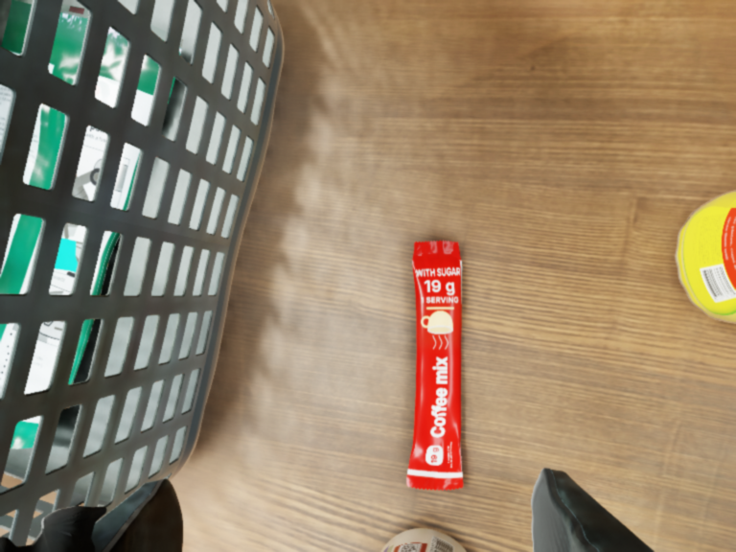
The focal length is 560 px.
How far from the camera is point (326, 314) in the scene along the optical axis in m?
0.377

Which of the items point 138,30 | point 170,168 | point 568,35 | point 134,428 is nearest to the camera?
point 138,30

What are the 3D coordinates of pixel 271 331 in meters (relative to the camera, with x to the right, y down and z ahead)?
(-0.067, 0.038, 0.385)

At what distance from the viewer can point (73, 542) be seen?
6.1cm

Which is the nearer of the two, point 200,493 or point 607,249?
point 607,249

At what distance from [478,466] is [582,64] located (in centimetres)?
26.0

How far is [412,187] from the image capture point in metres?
0.368

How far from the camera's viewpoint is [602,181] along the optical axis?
1.123ft

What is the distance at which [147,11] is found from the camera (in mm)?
213

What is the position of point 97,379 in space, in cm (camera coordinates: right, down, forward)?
(-11.4, 4.3, 23.4)

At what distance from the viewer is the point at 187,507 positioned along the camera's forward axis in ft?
1.284

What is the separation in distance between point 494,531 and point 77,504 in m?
0.262

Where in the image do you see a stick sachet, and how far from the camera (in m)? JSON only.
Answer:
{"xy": [443, 382], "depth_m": 0.347}

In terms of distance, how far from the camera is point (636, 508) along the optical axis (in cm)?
32.8

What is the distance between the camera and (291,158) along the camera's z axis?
38.8cm

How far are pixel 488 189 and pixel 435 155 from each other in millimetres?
41

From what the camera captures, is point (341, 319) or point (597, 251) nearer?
point (597, 251)

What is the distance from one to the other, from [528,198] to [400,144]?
92 millimetres
